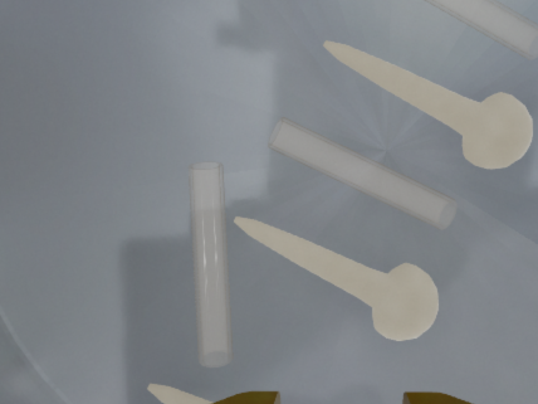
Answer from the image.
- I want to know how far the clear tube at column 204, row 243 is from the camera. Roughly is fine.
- 0.13 m
